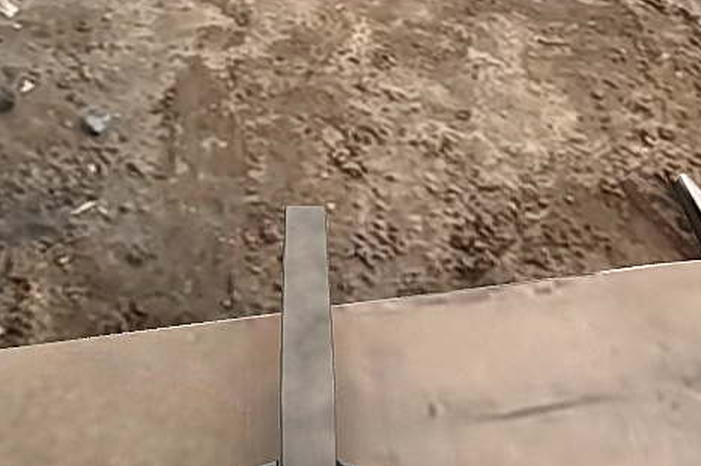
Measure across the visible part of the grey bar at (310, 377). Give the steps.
Real size ≈ 1.7 cm
Edges: (280, 377), (335, 377)
Size in the image = 335 - 280 = 55 px
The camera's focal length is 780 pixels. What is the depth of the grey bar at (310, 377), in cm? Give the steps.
Distance = focal length × real size / size in the image = 780 × 1.7 / 55 = 24.1 cm
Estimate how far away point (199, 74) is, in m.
0.561
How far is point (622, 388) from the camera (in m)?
0.276
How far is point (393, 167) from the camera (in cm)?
53.0
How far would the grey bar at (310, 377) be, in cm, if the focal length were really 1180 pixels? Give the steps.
Distance = focal length × real size / size in the image = 1180 × 1.7 / 55 = 36.5 cm
